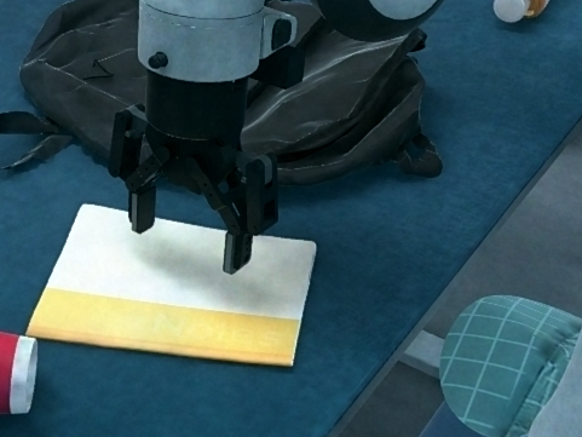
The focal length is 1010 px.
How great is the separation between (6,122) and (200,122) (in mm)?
322

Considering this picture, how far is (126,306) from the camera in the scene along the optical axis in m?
0.806

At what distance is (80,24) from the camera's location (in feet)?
3.746

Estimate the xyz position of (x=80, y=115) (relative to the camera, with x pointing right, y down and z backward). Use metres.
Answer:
(-0.207, -0.101, -0.995)

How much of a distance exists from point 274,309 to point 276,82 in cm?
17.9

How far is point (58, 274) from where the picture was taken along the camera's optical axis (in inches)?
32.62

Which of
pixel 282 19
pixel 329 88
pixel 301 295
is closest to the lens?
pixel 282 19

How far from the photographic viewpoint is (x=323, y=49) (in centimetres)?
111.0

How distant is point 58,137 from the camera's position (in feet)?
3.276

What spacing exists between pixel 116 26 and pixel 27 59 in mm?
110

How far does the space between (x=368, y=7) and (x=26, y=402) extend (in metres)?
0.353

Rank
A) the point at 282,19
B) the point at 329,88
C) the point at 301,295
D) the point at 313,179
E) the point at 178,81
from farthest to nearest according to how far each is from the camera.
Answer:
the point at 329,88, the point at 313,179, the point at 301,295, the point at 282,19, the point at 178,81

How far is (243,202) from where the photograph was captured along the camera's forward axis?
776 mm

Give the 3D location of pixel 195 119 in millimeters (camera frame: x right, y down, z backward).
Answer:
(-68, -71, -720)

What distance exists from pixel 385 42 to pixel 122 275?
1.254ft

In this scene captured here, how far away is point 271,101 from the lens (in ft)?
3.399

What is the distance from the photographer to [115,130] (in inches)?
31.25

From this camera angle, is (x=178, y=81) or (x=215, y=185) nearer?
(x=178, y=81)

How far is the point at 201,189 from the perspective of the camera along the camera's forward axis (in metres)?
0.761

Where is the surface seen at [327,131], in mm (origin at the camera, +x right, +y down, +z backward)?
(34, -81, -938)

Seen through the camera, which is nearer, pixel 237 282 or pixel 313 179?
pixel 237 282

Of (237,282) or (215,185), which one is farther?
(237,282)

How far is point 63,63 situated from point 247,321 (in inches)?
17.36
